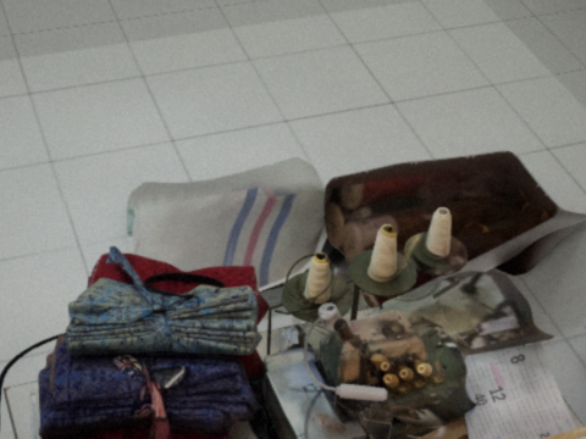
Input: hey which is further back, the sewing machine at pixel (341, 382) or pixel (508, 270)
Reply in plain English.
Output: Pixel (508, 270) is further away.
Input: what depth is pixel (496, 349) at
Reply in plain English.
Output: It's roughly 202 centimeters from the lens.
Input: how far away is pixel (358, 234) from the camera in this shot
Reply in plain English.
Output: 281 centimeters, roughly.
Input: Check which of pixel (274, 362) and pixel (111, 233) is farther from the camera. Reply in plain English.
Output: Pixel (111, 233), I'd say.
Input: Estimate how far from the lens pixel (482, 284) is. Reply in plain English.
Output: I'd estimate 208 centimeters.
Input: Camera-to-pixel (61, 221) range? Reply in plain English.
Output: Depth: 327 centimeters.
